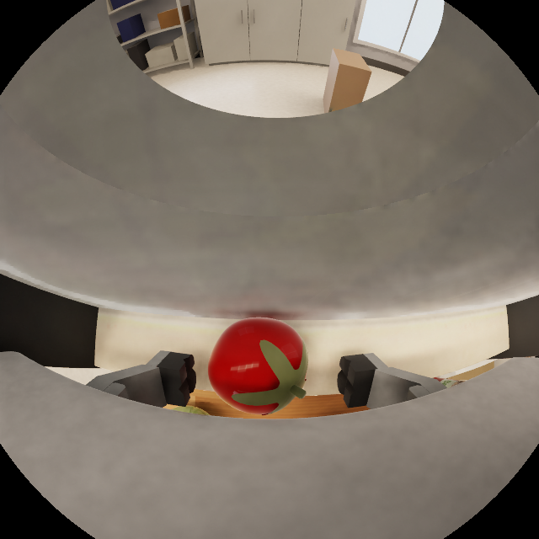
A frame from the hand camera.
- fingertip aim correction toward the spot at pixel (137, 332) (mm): 75 left, then 6 up
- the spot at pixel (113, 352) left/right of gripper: left
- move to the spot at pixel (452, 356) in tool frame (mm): 123 right, then 15 down, then 11 forward
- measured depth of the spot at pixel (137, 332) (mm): 109
